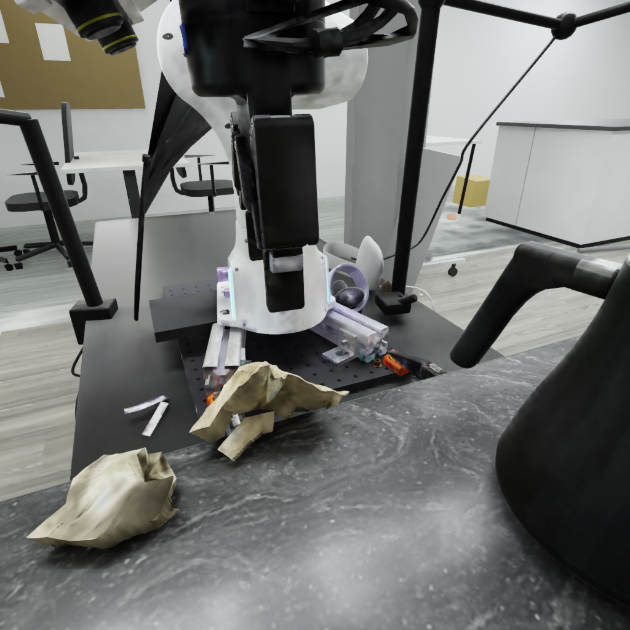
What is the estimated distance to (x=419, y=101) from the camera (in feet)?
2.139

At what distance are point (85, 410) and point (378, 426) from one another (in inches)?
16.00

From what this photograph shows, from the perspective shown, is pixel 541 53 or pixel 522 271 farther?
pixel 541 53

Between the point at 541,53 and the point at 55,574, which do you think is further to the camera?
the point at 541,53

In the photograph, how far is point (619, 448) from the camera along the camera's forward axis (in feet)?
0.656

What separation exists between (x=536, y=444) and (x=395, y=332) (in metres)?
0.495

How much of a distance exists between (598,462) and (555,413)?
0.032 m

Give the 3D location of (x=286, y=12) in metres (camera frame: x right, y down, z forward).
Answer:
(-0.013, -0.139, 0.196)

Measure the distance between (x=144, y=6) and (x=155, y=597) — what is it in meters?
0.315

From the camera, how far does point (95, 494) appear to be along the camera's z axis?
0.239 m

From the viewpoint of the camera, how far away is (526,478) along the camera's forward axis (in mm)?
240

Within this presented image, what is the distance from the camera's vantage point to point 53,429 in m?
1.594

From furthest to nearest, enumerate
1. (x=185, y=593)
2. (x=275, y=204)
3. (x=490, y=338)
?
(x=490, y=338)
(x=185, y=593)
(x=275, y=204)

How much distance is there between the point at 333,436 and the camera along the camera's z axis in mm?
322

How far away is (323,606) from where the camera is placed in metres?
0.213

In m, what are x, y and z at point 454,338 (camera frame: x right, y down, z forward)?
(0.234, 0.039, 0.714)

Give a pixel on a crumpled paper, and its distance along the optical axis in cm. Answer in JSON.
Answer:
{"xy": [250, 387], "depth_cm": 28.4}

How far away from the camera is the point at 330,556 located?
236mm
